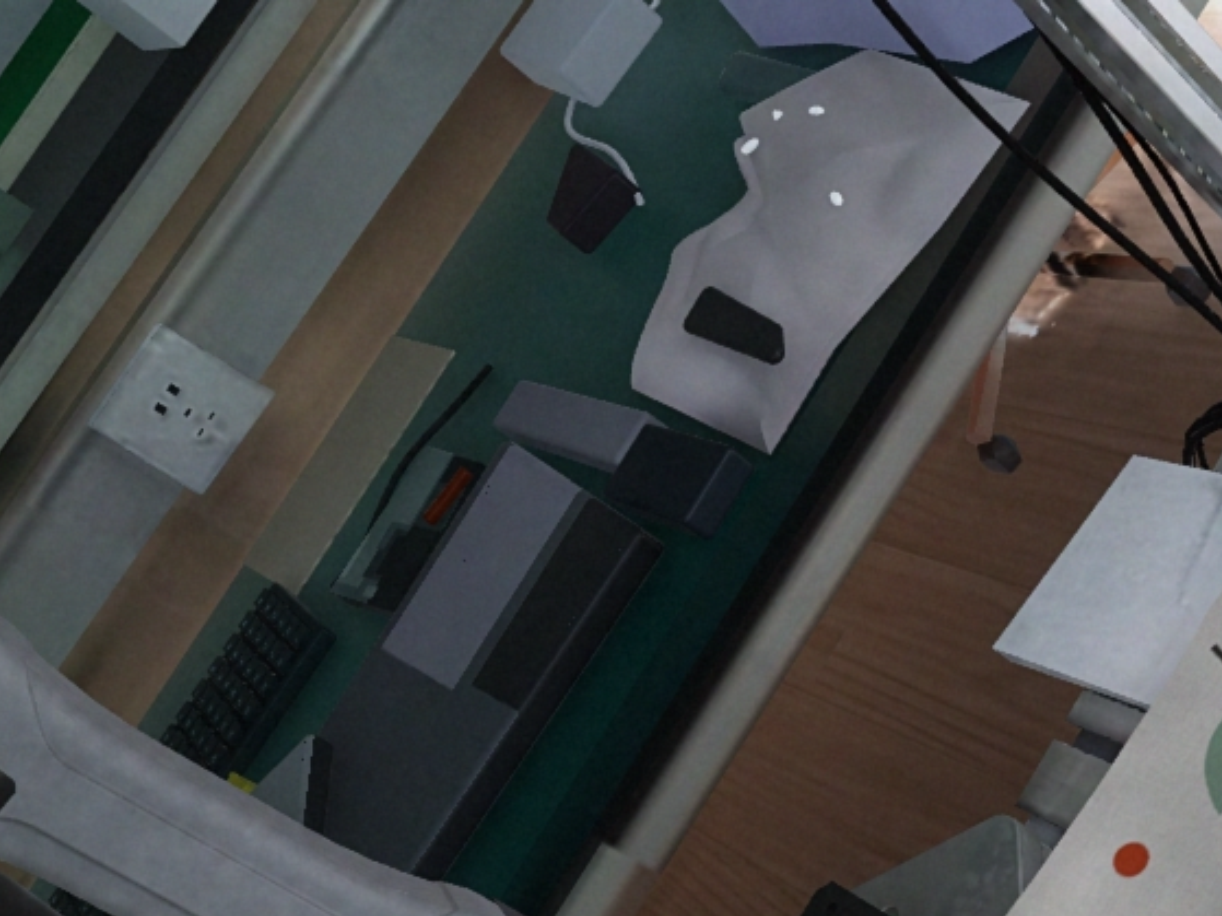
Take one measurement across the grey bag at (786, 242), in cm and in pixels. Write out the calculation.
Physical size ≈ 23.7 cm
Edges: (666, 404), (919, 65)
Apparent size = √((919 - 666)² + (404 - 65)²) = 423 px
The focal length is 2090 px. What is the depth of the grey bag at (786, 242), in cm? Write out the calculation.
Depth = focal length · physical size / apparent size = 2090 · 23.7 / 423 = 117.1 cm
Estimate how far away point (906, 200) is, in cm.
109.6
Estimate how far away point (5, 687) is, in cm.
61.2
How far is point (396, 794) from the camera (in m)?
1.148
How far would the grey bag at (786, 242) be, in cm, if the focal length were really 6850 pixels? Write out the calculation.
Depth = focal length · physical size / apparent size = 6850 · 23.7 / 423 = 383.8 cm
